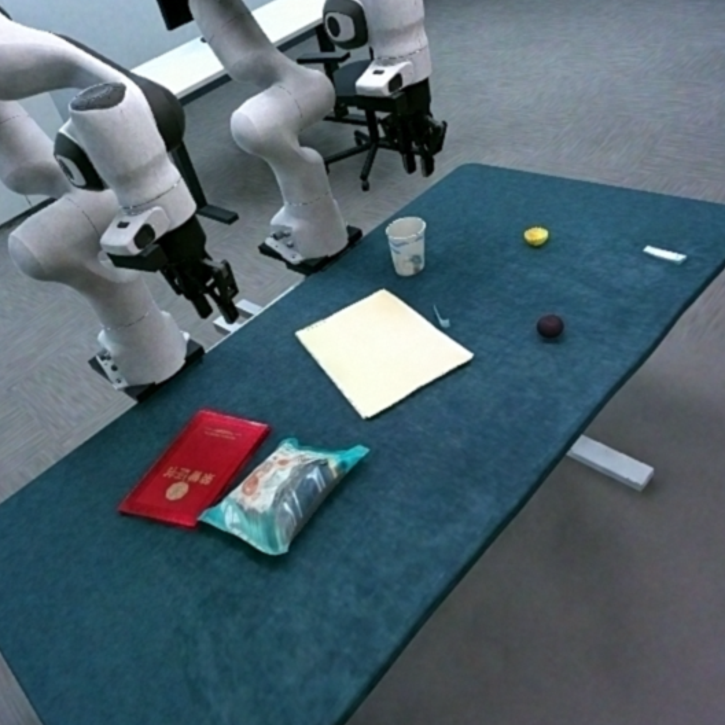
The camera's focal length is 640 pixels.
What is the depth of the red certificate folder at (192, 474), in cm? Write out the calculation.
Physical span: about 22.6 cm
Edge pixels: (156, 519), (240, 418)
Span in the image = sqrt((240 - 156)^2 + (519 - 418)^2) = 131 px
Depth = focal length * physical span / span in the image = 640 * 22.6 / 131 = 110.4 cm
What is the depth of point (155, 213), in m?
0.80
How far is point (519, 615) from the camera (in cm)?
152.9
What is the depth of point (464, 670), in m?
1.47
